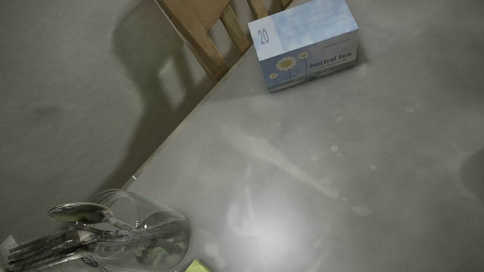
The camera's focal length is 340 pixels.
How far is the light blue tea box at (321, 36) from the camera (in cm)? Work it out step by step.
Physical size ≈ 12.8 cm
Edge pixels: (257, 57), (357, 25)
Apparent size = √((357 − 257)² + (57 − 25)²) = 105 px
Depth = focal length × physical size ÷ apparent size = 340 × 12.8 ÷ 105 = 41.4 cm
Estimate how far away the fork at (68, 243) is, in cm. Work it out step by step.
Physical size ≈ 2.1 cm
Edge pixels: (65, 232), (71, 253)
Apparent size = √((71 − 65)² + (253 − 232)²) = 22 px
Depth = focal length × physical size ÷ apparent size = 340 × 2.1 ÷ 22 = 32.5 cm
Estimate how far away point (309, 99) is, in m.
0.484
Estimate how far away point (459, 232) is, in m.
0.374
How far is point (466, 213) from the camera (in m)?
0.380
